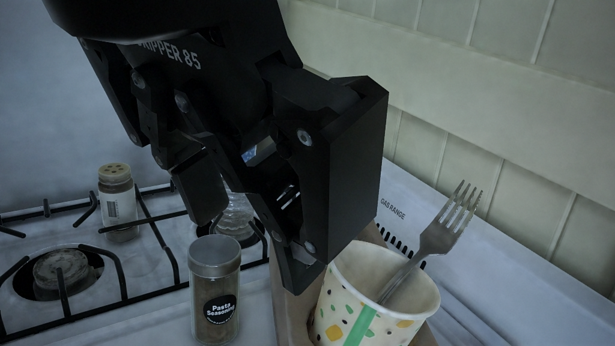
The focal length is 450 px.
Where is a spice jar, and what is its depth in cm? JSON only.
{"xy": [219, 307], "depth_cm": 37.5}
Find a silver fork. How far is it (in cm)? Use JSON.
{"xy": [442, 239], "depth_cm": 35.9}
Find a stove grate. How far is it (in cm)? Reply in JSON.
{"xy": [116, 261], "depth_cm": 50.8}
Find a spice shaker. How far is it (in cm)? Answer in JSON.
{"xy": [112, 193], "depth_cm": 58.3}
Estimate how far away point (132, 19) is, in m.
0.110
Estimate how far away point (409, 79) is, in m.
0.572
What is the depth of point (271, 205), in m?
0.155
